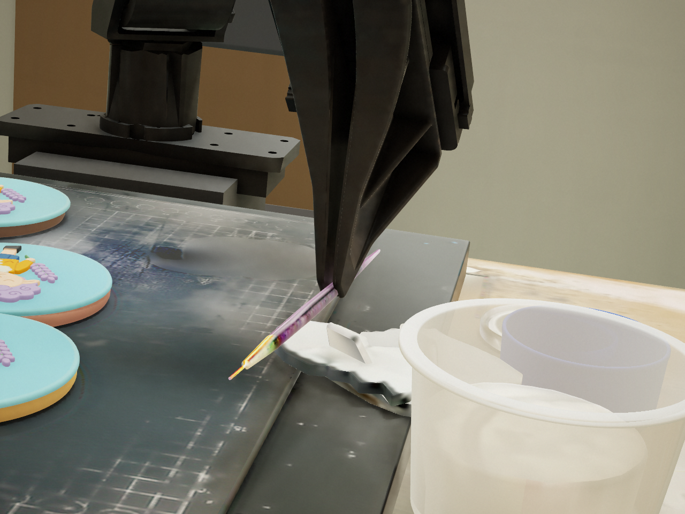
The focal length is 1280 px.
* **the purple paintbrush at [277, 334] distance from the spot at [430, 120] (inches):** 4.9
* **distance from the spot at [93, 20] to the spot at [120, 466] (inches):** 18.6
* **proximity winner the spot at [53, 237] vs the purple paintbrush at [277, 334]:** purple paintbrush at [277, 334]
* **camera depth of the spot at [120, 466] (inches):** 17.6
